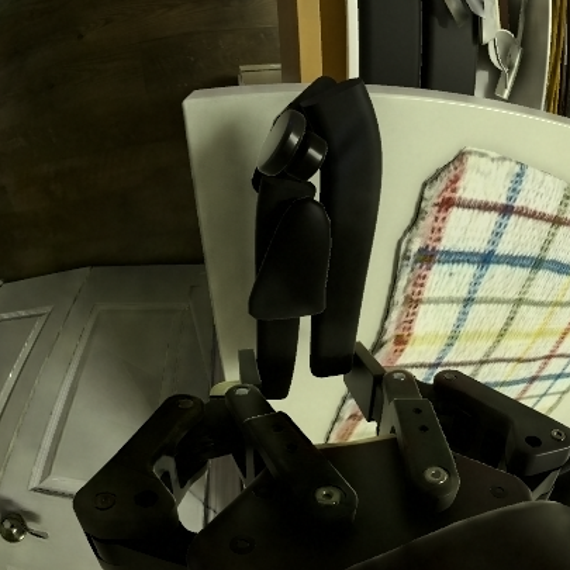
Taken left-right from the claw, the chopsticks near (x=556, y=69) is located 27 cm to the right.
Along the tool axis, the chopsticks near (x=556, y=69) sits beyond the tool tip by 8 cm.
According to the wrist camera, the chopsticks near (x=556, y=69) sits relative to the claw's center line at 23 cm up.
